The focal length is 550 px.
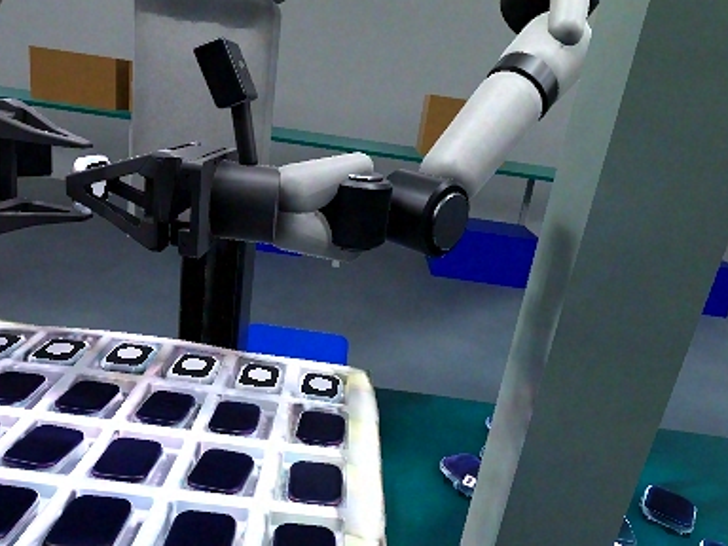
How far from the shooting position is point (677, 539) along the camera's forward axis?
44.0 centimetres

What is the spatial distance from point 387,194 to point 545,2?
0.26 metres

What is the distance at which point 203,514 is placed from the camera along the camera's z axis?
322 mm

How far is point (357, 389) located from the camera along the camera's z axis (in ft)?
1.60

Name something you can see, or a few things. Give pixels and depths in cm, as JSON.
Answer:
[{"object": "white watch tray", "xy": [262, 495], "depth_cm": 34.5}]

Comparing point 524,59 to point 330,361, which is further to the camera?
point 330,361

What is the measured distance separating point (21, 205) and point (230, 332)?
50.4cm

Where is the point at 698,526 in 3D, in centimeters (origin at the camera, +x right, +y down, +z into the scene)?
(27.5, 20.9, 46.0)

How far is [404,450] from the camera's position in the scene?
498 mm

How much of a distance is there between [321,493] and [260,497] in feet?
0.13

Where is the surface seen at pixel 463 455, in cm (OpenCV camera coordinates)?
(8.7, 16.0, 48.5)

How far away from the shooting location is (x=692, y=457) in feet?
1.83

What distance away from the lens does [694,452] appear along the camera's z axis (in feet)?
1.87

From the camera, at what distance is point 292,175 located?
38.6 centimetres

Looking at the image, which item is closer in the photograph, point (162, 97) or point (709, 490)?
point (709, 490)

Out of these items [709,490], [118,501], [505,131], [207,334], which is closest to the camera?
[118,501]

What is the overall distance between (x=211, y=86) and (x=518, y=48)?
0.926 feet

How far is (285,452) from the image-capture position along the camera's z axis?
0.39 metres
